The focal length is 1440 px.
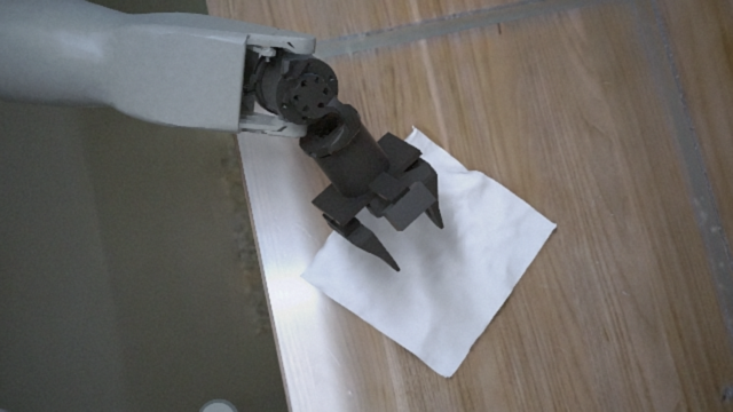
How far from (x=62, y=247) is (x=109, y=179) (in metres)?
0.139

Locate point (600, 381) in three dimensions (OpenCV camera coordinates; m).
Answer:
(0.239, 0.179, 1.473)

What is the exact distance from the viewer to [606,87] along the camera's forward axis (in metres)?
1.540

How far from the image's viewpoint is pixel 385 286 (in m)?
1.499

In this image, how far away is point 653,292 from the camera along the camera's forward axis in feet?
4.893

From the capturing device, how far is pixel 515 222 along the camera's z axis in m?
1.506

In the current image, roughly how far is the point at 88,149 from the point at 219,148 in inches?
8.73

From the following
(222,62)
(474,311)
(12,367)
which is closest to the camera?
(222,62)

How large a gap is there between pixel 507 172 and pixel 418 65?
0.151 meters

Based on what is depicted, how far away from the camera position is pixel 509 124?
1.534 m

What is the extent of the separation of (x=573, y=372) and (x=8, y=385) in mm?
1199

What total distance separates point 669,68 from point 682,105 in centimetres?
4.4

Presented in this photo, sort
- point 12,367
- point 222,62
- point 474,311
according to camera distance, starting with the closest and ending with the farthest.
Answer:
point 222,62 → point 474,311 → point 12,367

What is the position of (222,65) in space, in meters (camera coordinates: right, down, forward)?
(-0.127, -0.124, 1.272)

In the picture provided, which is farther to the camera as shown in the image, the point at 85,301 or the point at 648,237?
the point at 85,301

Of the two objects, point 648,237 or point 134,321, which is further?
point 134,321

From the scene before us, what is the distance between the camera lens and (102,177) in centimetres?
243.4

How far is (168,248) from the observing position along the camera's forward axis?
240.5 centimetres

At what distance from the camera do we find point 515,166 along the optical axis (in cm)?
152.4

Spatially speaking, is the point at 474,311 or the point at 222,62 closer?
the point at 222,62

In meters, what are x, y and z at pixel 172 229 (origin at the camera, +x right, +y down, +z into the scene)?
(-0.324, 0.039, 2.412)

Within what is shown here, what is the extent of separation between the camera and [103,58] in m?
1.281

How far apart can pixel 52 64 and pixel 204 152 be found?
1.158 meters
